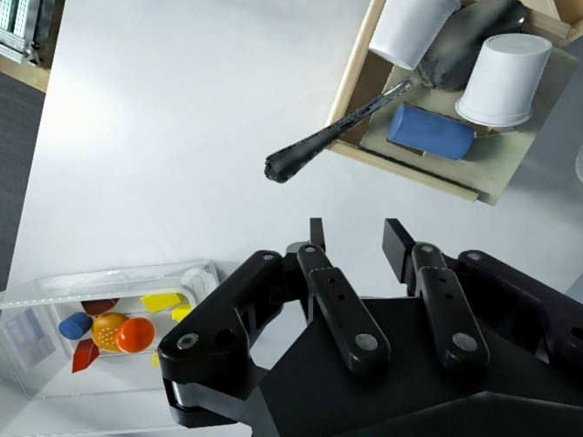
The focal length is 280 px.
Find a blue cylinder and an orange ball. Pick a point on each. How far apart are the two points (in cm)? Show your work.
Blue cylinder: at (449, 141), depth ≈ 20.9 cm
Orange ball: at (139, 334), depth ≈ 40.2 cm
Difference in the image plane ≈ 42.2 cm
Depth difference = 40.2 − 20.9 = 19.3 cm
Total distance = √(difference in the image plane² + depth difference²) = √(42.2² + 19.3²) = 46.4 cm
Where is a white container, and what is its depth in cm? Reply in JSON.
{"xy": [426, 9], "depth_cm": 17.3}
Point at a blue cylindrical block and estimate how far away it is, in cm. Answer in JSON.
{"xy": [77, 330], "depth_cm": 42.3}
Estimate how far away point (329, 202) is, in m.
0.386
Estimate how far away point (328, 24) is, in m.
0.326
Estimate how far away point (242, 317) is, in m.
0.102
